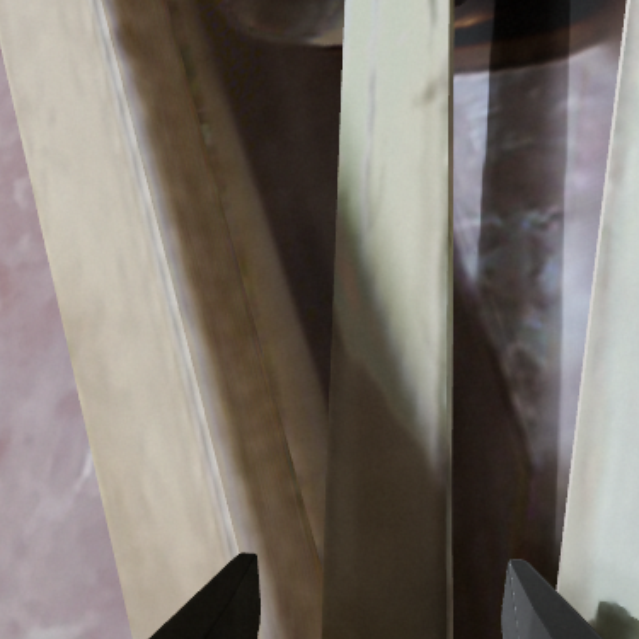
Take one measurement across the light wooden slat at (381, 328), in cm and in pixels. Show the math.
Actual span ~ 2.7 cm
Edge pixels: (332, 328), (452, 329)
Span in the image = sqrt((452 - 332)**2 + (329 - 328)**2) = 120 px
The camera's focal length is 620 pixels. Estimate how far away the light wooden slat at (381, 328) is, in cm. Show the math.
Depth = focal length * actual span / span in the image = 620 * 2.7 / 120 = 13.9 cm
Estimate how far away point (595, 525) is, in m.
0.15
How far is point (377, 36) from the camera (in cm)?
14.4
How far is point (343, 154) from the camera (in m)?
0.14
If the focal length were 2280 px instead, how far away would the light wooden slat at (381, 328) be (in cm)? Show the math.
Depth = focal length * actual span / span in the image = 2280 * 2.7 / 120 = 51.3 cm
